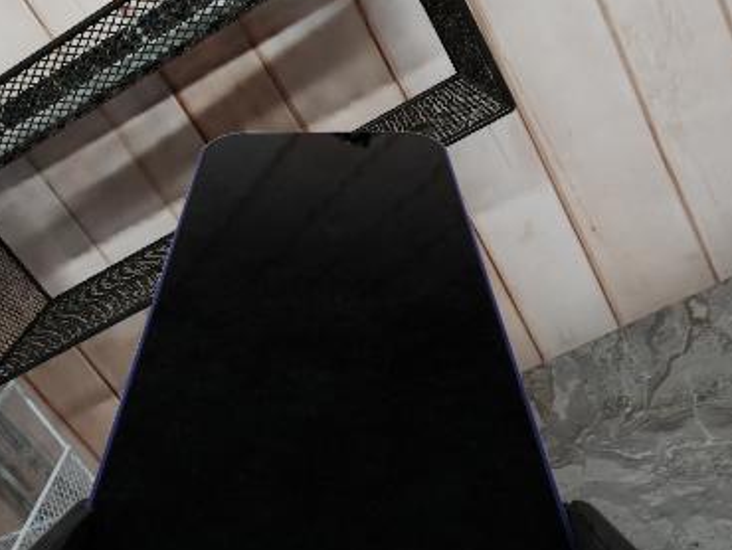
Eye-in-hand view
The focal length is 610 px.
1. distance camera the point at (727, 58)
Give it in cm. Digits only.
43.5
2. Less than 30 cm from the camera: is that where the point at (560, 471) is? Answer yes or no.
No
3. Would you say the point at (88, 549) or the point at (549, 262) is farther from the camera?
point at (549, 262)
